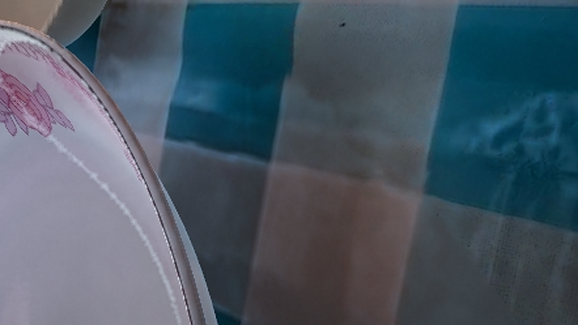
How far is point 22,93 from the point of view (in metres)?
0.16

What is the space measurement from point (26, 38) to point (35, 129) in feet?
0.14

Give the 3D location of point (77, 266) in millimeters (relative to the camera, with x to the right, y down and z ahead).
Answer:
(-56, 28, 166)

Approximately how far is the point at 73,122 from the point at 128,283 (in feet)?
0.14

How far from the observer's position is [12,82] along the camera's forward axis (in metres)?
0.15

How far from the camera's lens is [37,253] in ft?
0.59

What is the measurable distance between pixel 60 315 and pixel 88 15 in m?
0.12

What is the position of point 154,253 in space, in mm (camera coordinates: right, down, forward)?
(-31, 21, 143)

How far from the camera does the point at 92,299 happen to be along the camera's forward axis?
161 millimetres

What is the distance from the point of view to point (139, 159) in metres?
0.10

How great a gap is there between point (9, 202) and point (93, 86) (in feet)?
0.31

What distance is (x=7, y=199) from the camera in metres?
0.19

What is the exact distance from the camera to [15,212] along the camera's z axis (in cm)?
18.6

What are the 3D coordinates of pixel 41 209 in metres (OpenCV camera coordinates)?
(-0.071, 0.013, 0.179)

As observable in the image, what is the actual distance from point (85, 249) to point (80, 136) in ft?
0.10

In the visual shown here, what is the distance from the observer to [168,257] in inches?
5.42

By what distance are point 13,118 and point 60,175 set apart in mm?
20

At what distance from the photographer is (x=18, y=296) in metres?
0.19
